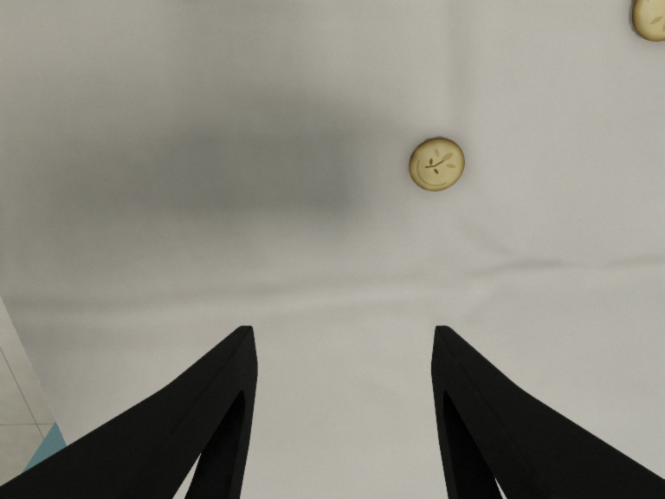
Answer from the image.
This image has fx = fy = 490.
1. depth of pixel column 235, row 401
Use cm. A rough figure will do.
10cm
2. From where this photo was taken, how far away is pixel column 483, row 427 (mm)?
75mm
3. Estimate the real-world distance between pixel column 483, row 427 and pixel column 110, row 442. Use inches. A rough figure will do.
2in
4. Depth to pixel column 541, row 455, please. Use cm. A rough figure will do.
6cm
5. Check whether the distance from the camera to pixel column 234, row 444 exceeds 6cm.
Yes
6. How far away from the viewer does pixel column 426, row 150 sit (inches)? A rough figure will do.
8in
